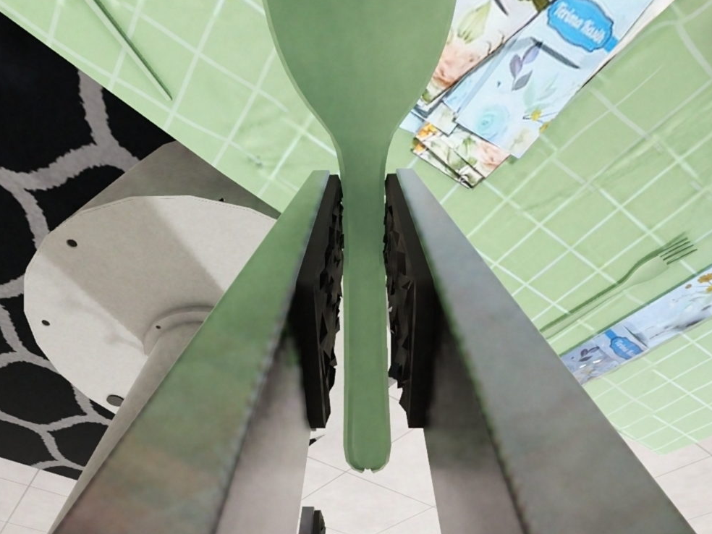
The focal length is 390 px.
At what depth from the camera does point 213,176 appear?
460 millimetres

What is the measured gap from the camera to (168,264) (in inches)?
18.51

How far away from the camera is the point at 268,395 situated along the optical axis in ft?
0.097

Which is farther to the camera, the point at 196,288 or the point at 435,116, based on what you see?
the point at 196,288

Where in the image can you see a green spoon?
[365, 48]

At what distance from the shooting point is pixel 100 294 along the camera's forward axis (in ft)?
1.643

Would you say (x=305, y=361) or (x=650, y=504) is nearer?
(x=650, y=504)

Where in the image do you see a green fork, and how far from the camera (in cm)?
[655,267], 35.1 cm

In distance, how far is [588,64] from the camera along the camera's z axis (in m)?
0.241

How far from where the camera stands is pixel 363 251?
0.305ft

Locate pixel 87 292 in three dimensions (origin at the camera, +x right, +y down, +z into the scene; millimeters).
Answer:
(-346, 33, 499)

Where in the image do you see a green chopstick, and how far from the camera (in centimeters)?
(115, 32), 24.4 centimeters

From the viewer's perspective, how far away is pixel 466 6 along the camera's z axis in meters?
0.223

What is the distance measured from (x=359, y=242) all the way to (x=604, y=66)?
25.5 centimetres

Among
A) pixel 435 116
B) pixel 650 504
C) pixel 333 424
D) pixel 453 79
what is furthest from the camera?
pixel 333 424

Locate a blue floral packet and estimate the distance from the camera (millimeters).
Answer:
(679, 314), 363 millimeters

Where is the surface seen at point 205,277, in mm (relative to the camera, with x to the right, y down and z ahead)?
(-186, 13, 481)

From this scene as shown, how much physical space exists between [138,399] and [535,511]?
48.8 cm

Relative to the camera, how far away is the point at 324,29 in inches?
2.97

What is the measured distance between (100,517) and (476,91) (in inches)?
11.12

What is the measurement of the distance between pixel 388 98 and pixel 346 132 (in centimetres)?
1.1
